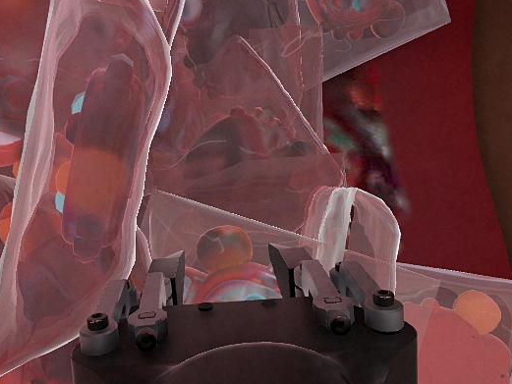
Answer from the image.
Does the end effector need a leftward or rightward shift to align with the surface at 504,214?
Right.
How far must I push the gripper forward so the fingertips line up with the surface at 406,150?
That'd be 155 mm.
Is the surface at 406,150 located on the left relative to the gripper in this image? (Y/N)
N
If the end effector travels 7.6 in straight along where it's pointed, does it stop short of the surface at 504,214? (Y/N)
N
